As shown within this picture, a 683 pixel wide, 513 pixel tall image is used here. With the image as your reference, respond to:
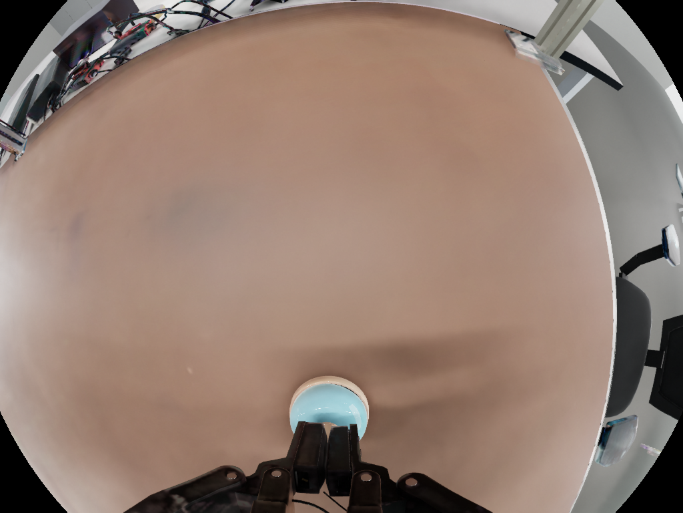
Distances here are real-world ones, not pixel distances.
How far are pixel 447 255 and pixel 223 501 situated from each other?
222 mm

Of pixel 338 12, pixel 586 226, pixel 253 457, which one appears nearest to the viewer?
pixel 253 457

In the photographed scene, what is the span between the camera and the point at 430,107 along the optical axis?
0.23m

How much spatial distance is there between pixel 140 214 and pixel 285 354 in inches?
8.26

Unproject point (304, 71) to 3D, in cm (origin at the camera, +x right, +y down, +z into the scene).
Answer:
(-4.2, -20.8, 23.7)

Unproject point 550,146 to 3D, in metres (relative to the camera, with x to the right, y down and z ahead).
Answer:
(0.260, -0.136, 0.226)

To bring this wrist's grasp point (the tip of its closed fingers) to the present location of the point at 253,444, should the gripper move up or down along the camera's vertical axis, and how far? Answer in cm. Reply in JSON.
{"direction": "down", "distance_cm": 5.9}

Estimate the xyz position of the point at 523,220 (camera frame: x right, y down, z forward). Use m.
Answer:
(0.181, -0.036, 0.212)

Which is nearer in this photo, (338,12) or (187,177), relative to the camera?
(187,177)

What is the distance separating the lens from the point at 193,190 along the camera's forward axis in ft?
0.71

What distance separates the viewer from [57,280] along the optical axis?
204mm

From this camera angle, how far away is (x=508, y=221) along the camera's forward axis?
8.34 inches

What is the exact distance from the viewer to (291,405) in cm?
17.9

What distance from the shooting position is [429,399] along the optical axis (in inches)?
7.47

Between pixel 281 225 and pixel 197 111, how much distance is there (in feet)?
0.60

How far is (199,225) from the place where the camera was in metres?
0.21

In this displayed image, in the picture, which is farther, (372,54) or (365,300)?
(372,54)

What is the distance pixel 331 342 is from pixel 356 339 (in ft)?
0.07

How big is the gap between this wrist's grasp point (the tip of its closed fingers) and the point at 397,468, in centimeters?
11.3

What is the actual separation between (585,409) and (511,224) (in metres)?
0.27

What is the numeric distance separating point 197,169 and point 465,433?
0.36 m

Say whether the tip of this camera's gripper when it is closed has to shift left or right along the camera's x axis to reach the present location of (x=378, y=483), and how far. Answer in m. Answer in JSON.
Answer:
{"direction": "right", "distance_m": 0.023}

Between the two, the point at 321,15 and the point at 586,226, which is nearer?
the point at 586,226

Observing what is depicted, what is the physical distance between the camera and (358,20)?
25.0 centimetres

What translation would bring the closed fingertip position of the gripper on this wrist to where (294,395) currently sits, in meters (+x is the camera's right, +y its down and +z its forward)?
(-0.029, -0.001, 0.050)

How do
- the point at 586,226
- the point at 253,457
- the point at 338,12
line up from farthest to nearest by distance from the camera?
the point at 338,12, the point at 586,226, the point at 253,457

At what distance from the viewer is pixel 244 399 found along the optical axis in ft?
0.62
